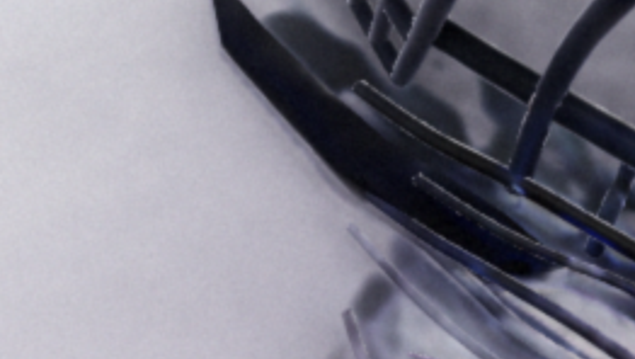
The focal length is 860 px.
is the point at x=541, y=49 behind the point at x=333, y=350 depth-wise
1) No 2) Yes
2

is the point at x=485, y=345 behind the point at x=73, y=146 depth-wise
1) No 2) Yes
1

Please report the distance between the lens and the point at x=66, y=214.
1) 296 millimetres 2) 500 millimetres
1

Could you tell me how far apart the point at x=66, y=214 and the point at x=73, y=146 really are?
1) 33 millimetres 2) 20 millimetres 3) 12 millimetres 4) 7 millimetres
1

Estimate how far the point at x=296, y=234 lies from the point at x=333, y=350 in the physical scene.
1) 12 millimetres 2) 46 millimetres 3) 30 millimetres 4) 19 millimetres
2

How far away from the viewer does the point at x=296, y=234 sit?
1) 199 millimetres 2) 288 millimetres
2

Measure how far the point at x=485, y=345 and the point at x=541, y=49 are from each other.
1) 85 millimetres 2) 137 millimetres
2

